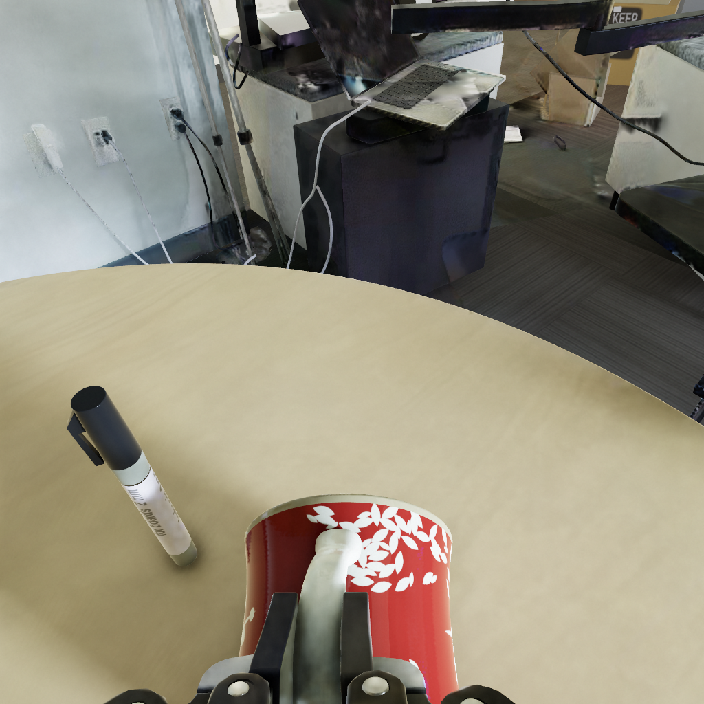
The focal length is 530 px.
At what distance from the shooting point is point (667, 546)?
0.29 m

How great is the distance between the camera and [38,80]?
1294 millimetres

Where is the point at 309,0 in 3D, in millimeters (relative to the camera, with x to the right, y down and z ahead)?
(-96, -789, 1181)

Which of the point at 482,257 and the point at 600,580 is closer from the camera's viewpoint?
the point at 600,580

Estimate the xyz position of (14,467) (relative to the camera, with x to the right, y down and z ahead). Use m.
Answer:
(-0.222, 0.076, 0.346)

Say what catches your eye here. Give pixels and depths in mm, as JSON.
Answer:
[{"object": "marker", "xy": [175, 537], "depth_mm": 270}]

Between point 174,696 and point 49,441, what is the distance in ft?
0.64

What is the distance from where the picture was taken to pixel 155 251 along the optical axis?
1.72 m

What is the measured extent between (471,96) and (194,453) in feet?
3.82

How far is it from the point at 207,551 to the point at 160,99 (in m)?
1.53

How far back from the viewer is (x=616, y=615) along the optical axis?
0.26 m

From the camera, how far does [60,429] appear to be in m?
0.37

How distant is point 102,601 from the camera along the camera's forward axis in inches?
11.07

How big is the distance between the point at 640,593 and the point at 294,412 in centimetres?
22.7

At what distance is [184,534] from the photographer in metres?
0.28

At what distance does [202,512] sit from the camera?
31.6 cm

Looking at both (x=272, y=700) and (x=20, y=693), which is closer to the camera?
(x=272, y=700)
